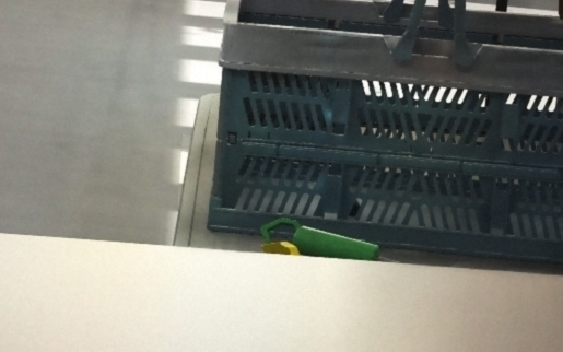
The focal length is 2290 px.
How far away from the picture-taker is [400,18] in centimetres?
180.0

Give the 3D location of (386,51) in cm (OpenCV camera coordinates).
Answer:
(7.4, -8.7, 161.0)

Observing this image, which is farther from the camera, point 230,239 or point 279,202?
point 279,202

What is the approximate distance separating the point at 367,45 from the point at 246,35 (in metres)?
0.09

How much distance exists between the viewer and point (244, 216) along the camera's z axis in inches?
64.41

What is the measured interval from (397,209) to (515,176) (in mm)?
87

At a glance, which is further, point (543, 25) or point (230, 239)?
point (543, 25)

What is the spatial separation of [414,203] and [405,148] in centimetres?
4.1

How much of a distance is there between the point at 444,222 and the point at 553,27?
0.778 feet

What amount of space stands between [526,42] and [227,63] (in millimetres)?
297

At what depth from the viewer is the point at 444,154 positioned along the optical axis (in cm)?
162.9

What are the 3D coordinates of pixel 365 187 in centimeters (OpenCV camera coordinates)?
(6.7, 0.9, 182.0)

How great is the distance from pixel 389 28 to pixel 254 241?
0.843 feet

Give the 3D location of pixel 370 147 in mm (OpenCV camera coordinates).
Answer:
(63, -21, 1628)

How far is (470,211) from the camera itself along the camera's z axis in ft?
5.81

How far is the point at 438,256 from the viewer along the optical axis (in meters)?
1.64

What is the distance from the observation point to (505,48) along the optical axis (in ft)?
5.28

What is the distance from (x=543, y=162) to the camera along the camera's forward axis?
5.347 ft

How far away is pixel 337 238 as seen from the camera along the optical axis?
154.8cm

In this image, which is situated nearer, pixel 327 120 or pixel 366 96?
pixel 327 120

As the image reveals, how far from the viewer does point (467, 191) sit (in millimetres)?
1822
